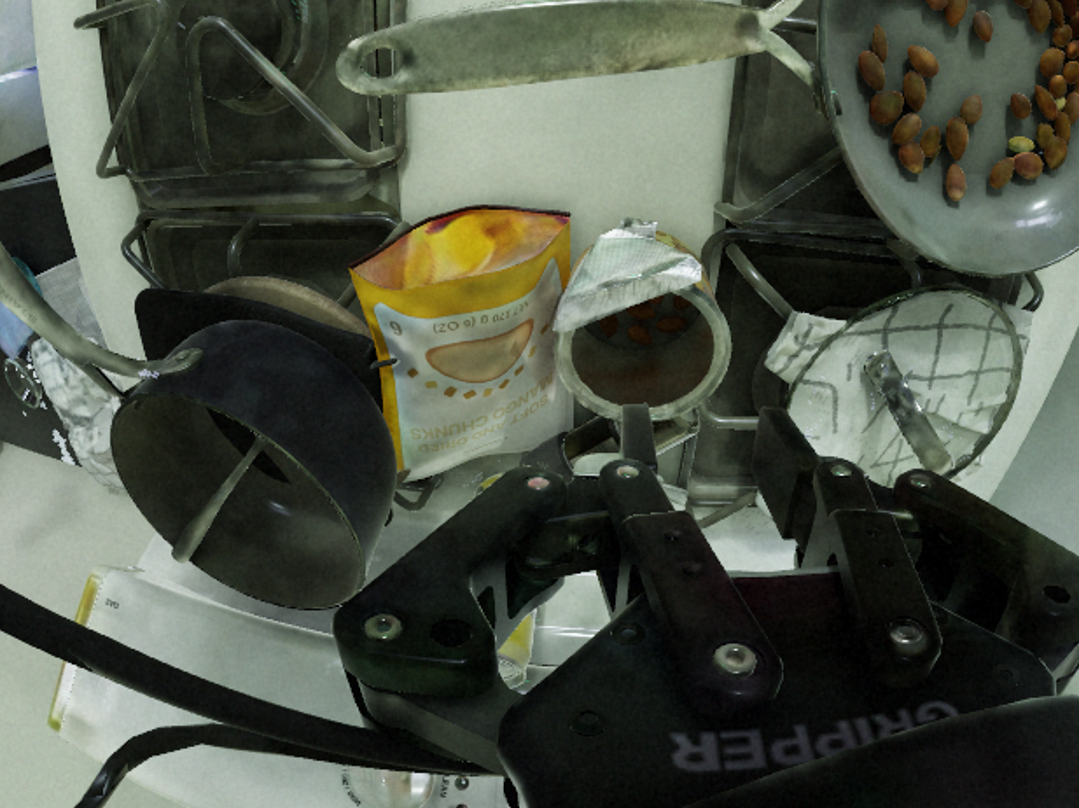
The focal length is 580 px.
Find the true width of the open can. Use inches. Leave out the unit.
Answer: 3.8
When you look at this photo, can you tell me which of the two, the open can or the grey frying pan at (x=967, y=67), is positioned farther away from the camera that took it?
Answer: open can
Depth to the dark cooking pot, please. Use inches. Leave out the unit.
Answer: 9.8
